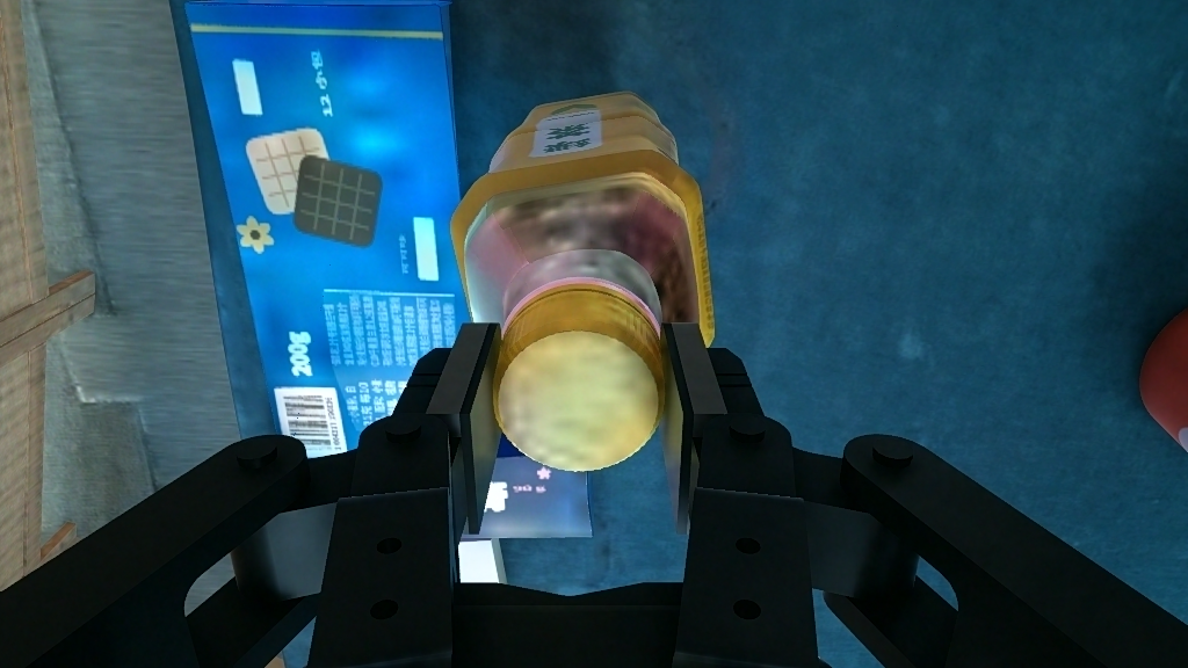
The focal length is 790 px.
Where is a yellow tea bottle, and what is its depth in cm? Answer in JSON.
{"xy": [555, 223], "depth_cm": 16.8}
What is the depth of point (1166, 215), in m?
0.381
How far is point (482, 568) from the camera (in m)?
0.448
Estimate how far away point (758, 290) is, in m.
0.397
